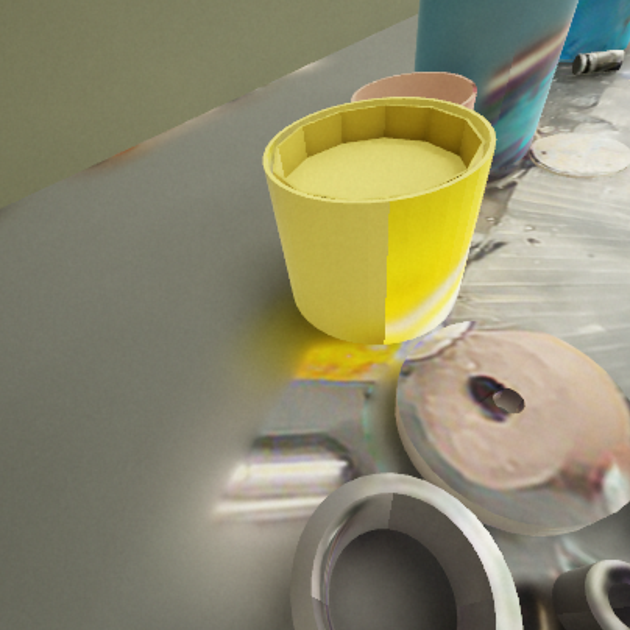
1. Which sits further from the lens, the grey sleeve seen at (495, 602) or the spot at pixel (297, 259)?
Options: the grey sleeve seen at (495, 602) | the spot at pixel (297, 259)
the spot at pixel (297, 259)
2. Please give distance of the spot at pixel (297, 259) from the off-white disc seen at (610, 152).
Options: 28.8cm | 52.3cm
28.8cm
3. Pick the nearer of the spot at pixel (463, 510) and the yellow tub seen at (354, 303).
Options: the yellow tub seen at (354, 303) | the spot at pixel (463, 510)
the spot at pixel (463, 510)
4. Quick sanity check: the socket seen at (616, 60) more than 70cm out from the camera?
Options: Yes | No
No
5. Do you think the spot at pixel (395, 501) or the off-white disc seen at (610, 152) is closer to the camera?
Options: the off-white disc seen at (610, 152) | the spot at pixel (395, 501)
the spot at pixel (395, 501)
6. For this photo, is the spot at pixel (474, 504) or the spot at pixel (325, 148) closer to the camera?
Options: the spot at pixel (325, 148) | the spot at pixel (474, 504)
the spot at pixel (474, 504)
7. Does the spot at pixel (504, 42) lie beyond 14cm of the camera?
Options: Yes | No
Yes
